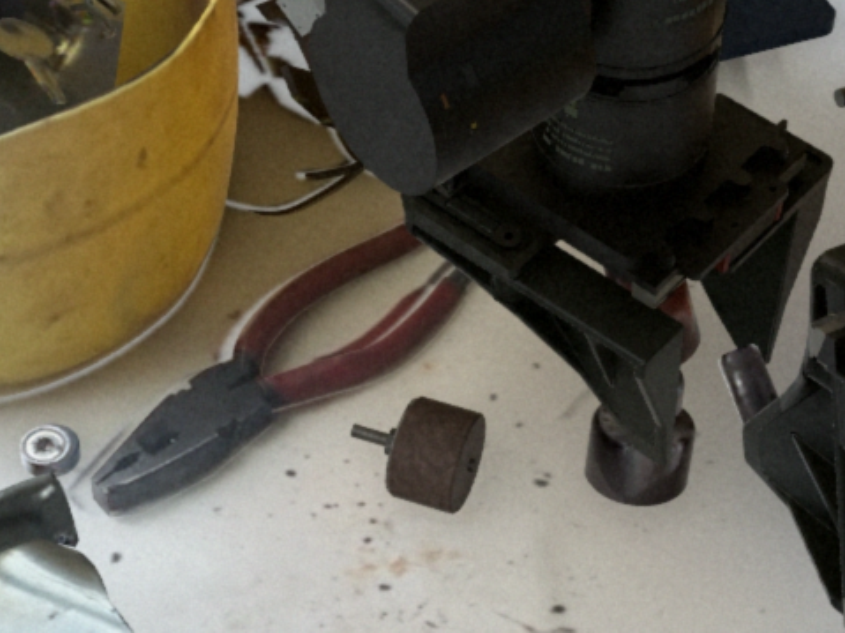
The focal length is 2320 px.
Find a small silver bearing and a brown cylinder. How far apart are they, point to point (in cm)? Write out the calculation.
Small silver bearing: at (41, 452), depth ≈ 83.0 cm
Brown cylinder: at (422, 446), depth ≈ 80.2 cm
Gap across the image ≈ 13.7 cm
Depth gap = 83.0 - 80.2 = 2.8 cm
Total distance = sqrt(gap across the image^2 + depth gap^2) = sqrt(13.7^2 + 2.8^2) = 14.0 cm
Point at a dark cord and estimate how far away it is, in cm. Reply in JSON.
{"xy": [358, 168], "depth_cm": 94.2}
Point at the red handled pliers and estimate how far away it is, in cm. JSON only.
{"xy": [193, 417], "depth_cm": 83.6}
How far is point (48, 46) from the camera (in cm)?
82.1
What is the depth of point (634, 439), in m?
0.78
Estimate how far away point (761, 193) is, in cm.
73.6
